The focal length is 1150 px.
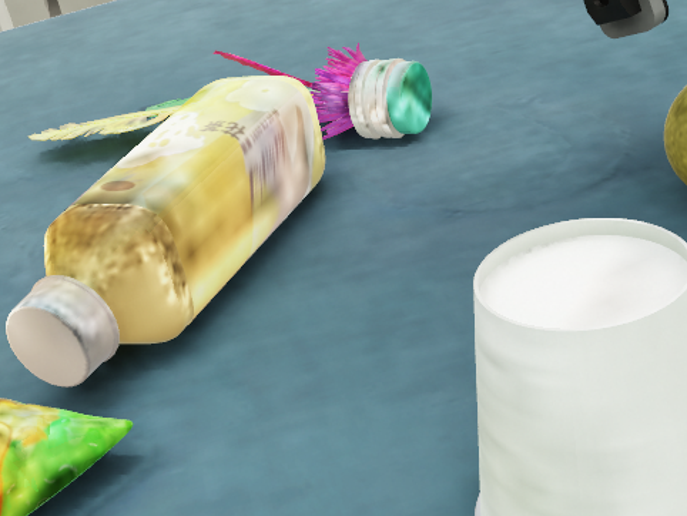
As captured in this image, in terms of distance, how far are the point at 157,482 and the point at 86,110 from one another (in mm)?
400

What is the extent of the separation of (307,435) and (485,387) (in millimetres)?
107

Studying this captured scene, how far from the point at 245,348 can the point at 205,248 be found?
1.81 inches

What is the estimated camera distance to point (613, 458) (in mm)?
281

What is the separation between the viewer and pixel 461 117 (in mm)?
596

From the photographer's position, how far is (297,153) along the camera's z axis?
0.524 meters

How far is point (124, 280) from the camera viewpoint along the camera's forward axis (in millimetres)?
429

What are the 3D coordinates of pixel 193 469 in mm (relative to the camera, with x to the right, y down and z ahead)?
(-51, 72, 385)

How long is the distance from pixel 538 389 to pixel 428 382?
12.4 centimetres

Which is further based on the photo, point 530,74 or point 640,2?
point 530,74

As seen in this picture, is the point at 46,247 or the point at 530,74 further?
the point at 530,74

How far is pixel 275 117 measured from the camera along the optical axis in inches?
20.11

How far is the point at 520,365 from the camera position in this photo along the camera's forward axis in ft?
0.919

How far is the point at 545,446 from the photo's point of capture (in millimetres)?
286

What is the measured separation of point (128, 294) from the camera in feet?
1.416

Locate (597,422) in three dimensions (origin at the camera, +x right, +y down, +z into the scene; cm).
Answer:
(6.0, 3.9, 27.8)

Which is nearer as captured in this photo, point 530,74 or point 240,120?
point 240,120
